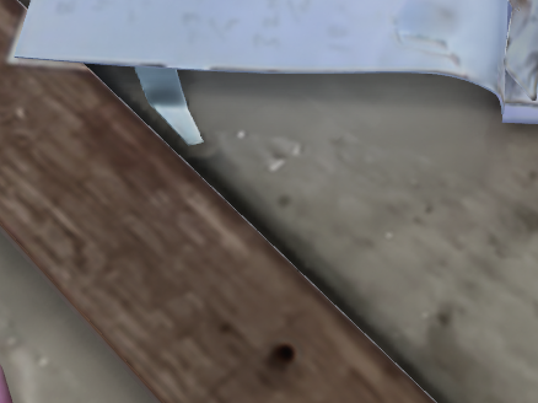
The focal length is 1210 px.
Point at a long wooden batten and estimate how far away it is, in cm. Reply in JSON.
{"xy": [172, 316], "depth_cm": 31.6}
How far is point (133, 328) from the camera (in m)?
0.314
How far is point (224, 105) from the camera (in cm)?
37.3
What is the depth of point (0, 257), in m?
0.341
